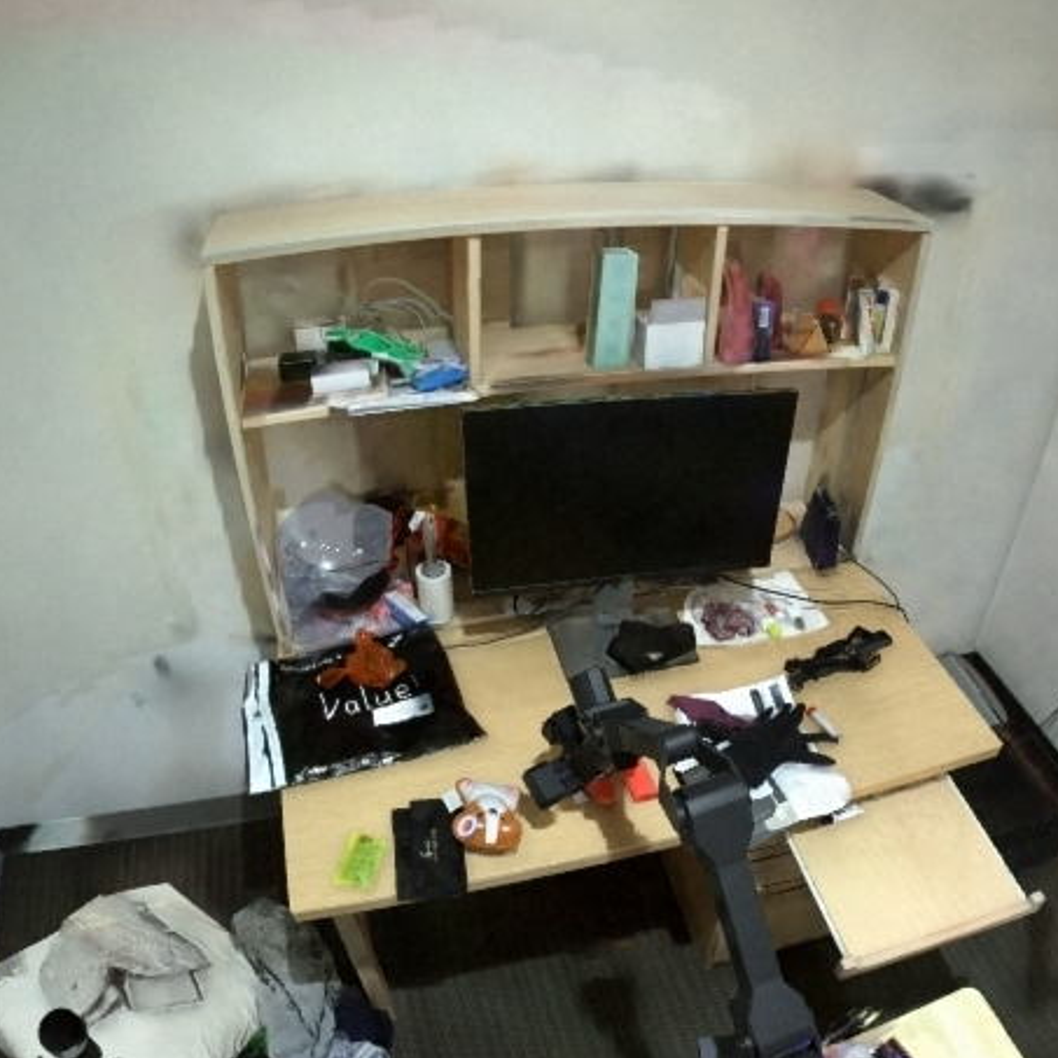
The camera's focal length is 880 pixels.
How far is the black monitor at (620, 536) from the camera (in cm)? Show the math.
True span ≈ 52.8 cm
Endpoints: (469, 545), (775, 528)
Span in pixels = √((775 − 469)² + (545 − 528)²) = 306 px
Depth = focal length × true span ÷ span in pixels = 880 × 52.8 ÷ 306 = 151.8 cm
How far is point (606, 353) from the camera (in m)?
1.42
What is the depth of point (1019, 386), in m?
2.07
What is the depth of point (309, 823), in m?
1.26
